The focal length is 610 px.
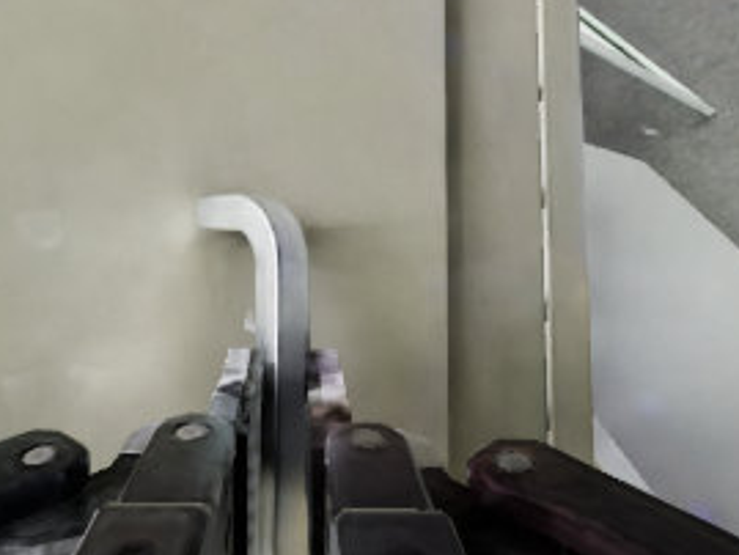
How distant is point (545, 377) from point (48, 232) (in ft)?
0.733

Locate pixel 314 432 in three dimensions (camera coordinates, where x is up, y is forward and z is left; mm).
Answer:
(-22, 95, 10)

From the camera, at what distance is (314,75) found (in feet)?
0.544

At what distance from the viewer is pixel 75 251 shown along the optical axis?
11.9 centimetres

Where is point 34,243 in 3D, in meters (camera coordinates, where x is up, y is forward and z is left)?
(0.008, 0.113, 0.068)

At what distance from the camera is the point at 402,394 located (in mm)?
195

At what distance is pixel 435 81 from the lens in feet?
0.676

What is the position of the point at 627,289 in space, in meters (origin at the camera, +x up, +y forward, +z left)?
(-0.002, 0.577, -0.215)

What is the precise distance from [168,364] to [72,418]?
0.076ft

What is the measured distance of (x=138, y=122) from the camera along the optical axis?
12.8cm

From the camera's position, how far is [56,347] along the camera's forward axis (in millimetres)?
117

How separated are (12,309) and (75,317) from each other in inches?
0.49

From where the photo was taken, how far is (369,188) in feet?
0.600

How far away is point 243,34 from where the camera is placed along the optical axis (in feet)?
0.484

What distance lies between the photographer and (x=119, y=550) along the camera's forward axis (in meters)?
0.056
